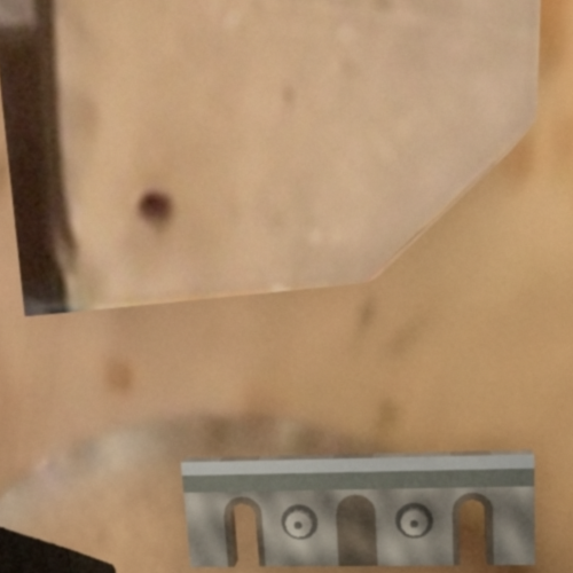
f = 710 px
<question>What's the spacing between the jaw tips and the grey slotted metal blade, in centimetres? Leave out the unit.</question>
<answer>7.4</answer>
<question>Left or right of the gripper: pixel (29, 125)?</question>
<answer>left</answer>
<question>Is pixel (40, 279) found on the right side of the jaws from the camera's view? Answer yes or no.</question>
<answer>No</answer>
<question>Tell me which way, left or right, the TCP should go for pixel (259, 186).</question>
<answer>left</answer>
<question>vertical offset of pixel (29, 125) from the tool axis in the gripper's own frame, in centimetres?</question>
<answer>5.4 up</answer>
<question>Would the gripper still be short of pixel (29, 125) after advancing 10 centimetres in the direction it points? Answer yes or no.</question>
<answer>No</answer>
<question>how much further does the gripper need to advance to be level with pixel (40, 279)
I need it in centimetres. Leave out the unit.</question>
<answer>5.1</answer>
